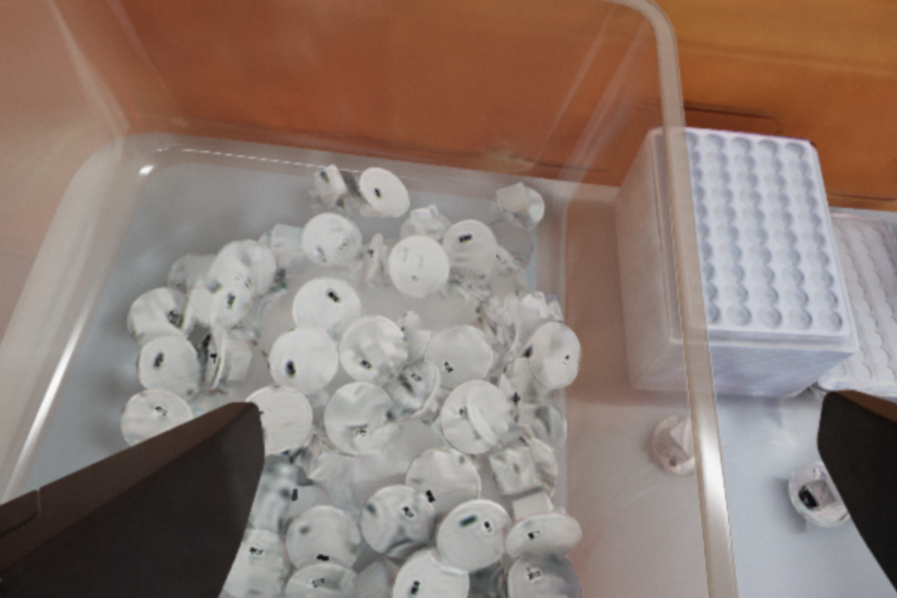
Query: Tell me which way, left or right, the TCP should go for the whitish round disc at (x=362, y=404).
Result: Left.
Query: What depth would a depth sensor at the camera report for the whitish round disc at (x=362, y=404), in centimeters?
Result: 31.8 centimeters.
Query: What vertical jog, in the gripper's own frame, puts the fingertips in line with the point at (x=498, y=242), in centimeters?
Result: Down 4.0 centimeters.
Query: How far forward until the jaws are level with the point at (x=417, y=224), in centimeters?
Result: 29.1 centimeters.
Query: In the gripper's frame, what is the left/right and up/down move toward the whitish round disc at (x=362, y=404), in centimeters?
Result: Left 6.2 centimeters, down 9.2 centimeters.
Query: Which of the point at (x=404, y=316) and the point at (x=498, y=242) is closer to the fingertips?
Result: The point at (x=404, y=316).
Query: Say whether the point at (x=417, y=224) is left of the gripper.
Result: Yes.
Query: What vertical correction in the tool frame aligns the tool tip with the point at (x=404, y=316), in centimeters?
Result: Down 6.0 centimeters.
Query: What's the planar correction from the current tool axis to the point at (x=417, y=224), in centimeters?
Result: Left 4.2 centimeters, down 3.0 centimeters.
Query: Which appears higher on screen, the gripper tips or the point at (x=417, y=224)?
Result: The point at (x=417, y=224).
